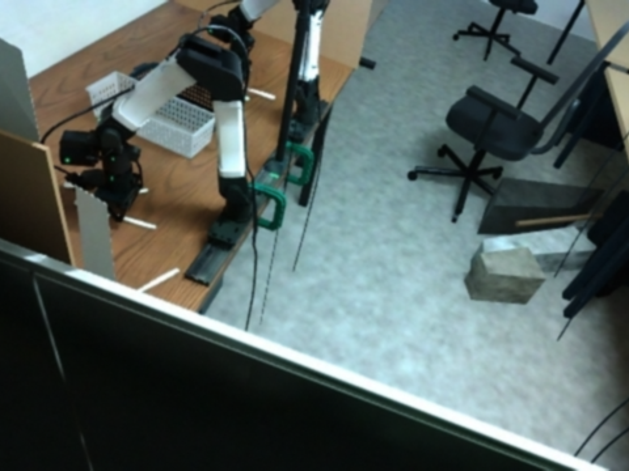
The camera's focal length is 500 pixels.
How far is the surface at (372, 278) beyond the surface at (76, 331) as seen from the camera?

1.64 m

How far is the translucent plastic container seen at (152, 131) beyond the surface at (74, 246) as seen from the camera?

0.27 m

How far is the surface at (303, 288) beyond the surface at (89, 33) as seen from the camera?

0.42 m

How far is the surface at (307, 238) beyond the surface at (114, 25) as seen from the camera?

0.52 m

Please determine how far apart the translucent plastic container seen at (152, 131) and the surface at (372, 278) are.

1.20 m

